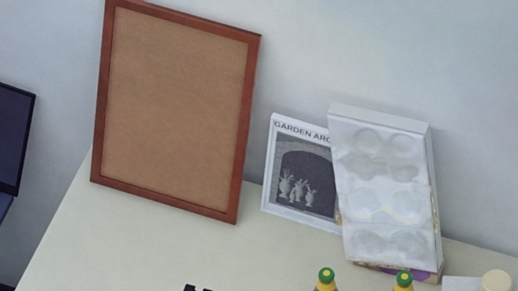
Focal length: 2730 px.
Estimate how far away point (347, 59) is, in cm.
475.1
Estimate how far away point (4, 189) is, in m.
5.291
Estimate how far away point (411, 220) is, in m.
4.838
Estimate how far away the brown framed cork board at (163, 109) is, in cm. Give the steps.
True size: about 29.8 cm
Edge pixels: (96, 100), (250, 121)
Size in pixels = sqrt((250 - 96)^2 + (121 - 100)^2) = 155 px
Depth = focal length * true size / size in pixels = 2730 * 29.8 / 155 = 524.9 cm
